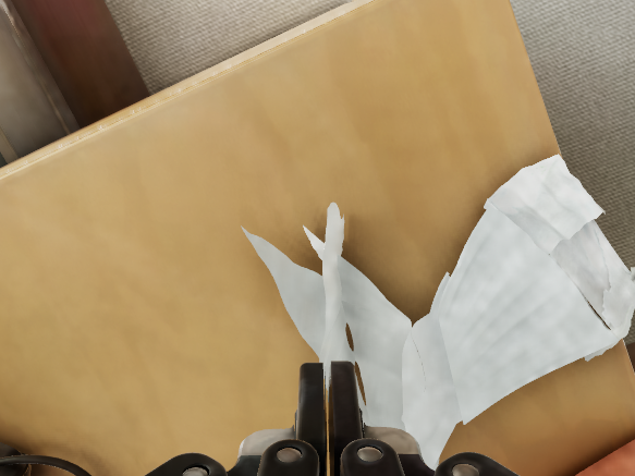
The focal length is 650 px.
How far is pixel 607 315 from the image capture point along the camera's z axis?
0.224 m

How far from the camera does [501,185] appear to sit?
0.225 m

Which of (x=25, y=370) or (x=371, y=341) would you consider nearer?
(x=371, y=341)

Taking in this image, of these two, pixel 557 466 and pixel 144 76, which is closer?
pixel 557 466

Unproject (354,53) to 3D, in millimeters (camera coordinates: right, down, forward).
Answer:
(12, -61, 213)

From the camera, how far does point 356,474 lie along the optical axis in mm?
124

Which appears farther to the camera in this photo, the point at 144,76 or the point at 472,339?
the point at 144,76

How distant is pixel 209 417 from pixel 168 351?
0.106 feet

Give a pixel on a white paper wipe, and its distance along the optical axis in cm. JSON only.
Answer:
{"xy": [507, 331], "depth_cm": 21.8}

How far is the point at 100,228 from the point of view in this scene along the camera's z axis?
23.3cm

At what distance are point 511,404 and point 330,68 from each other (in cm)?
14.4

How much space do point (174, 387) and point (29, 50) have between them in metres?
0.862

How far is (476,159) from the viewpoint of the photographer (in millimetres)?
222

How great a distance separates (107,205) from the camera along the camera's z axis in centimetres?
23.1

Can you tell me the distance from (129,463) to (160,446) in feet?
0.053

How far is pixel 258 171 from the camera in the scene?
0.740 ft

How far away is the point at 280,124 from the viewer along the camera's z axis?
0.221 metres

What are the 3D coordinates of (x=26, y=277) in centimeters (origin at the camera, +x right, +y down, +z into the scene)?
(-10.8, 1.5, 24.0)
